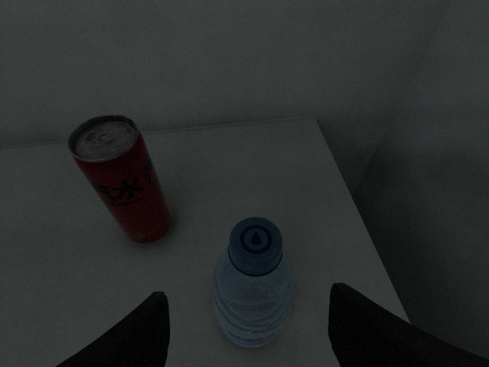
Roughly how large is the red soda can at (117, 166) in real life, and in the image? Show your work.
Physical span: about 14.5 cm
Opposite edges: (93, 117), (155, 241)
Apparent span = sqrt((155 - 93)^2 + (241 - 117)^2) = 139 px
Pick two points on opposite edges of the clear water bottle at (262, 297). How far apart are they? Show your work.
Physical span: about 5.9 cm
Opposite edges: (212, 293), (292, 300)
Apparent span = sqrt((292 - 212)^2 + (300 - 293)^2) = 80 px
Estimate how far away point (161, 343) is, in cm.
9.7
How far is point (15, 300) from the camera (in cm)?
29.8
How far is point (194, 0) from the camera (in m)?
0.318
